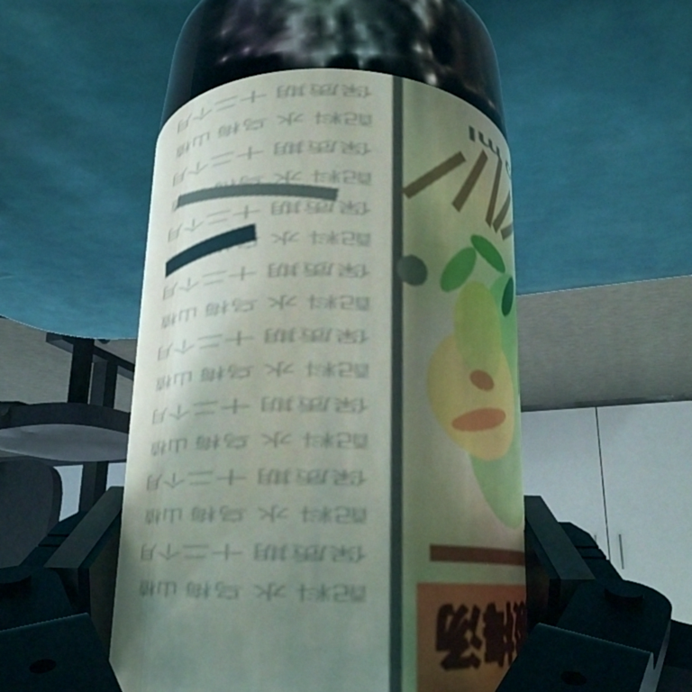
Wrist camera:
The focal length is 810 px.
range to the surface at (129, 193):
0.277 m
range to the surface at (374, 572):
0.107 m
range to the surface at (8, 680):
0.077 m
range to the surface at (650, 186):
0.271 m
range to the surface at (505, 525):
0.121 m
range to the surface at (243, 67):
0.131 m
